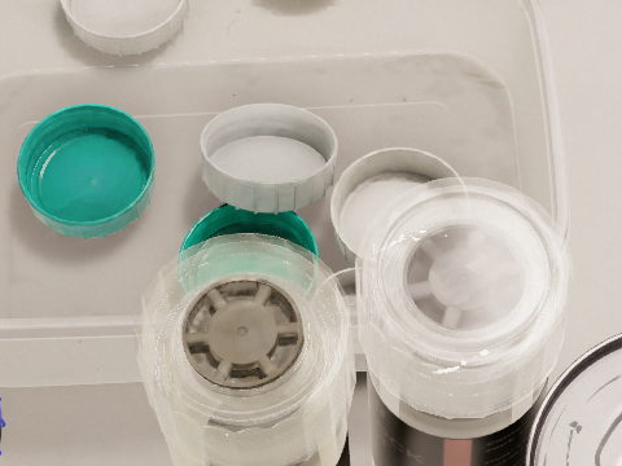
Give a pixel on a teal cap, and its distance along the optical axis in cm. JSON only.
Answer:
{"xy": [99, 157], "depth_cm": 59.2}

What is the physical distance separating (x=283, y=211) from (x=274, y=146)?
0.031 meters

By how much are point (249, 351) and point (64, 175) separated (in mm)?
183

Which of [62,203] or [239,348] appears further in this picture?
[62,203]

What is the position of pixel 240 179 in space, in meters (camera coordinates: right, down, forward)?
(-0.020, -0.015, 0.558)

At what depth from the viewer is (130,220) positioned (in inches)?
22.77

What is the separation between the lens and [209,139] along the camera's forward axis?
578 millimetres

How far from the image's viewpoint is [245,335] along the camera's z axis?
424 millimetres

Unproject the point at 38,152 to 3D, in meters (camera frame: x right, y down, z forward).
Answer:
(-0.082, -0.024, 0.591)

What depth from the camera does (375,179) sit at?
1.917 feet

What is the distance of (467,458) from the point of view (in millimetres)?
465

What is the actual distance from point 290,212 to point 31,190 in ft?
0.263

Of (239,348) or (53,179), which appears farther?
(53,179)

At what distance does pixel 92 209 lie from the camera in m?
0.584

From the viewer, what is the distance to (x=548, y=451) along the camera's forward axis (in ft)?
1.434

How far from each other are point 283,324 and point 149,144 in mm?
167

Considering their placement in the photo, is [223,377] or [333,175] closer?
[223,377]

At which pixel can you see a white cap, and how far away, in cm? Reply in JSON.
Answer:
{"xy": [236, 158], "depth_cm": 58.4}

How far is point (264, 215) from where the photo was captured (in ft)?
1.888
